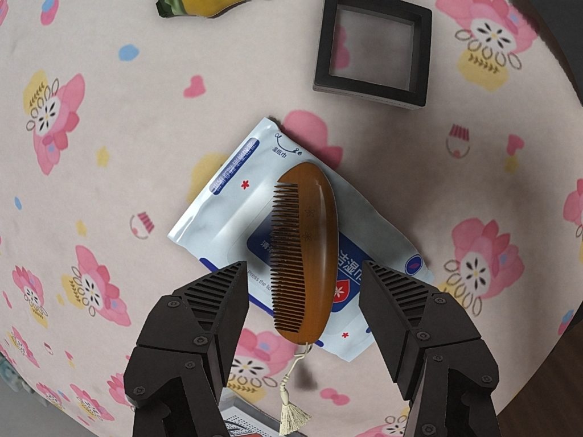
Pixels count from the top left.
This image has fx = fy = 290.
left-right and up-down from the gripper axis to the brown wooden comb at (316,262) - 0.7 centimetres right, 0.6 centimetres up
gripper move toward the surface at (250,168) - 3.2 centimetres left, 6.0 centimetres up, 2.9 centimetres forward
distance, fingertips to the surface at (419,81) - 13.6 centimetres
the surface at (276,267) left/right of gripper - left
